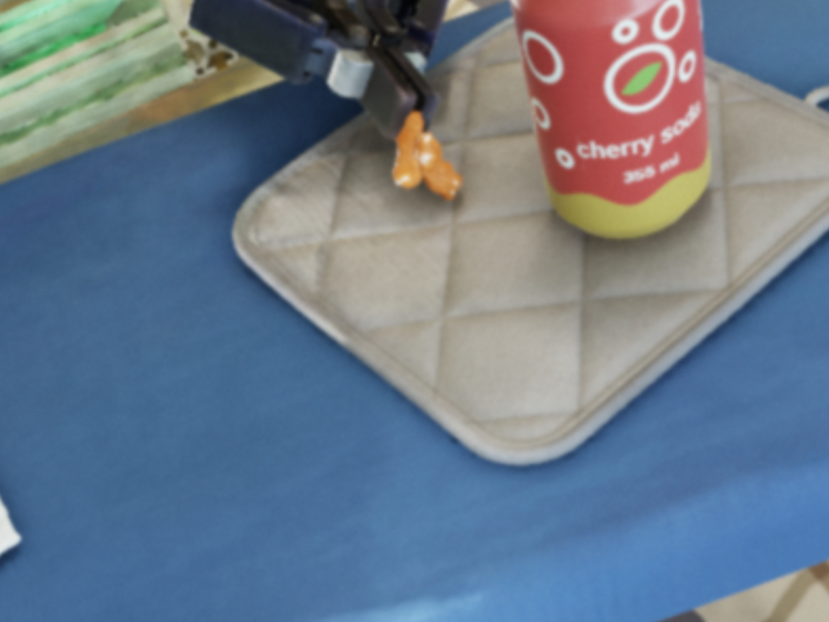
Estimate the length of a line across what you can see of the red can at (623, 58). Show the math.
Real size ≈ 6.3 cm
Edges: (523, 65), (704, 53)
Size in pixels = sqrt((704 - 523)^2 + (65 - 53)^2) = 181 px
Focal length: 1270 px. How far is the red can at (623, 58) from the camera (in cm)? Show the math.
Depth = focal length * real size / size in pixels = 1270 * 6.3 / 181 = 44.2 cm
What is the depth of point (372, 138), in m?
0.577
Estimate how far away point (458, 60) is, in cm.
60.3
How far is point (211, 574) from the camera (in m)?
0.458
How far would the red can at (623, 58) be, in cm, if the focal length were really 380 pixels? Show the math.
Depth = focal length * real size / size in pixels = 380 * 6.3 / 181 = 13.2 cm
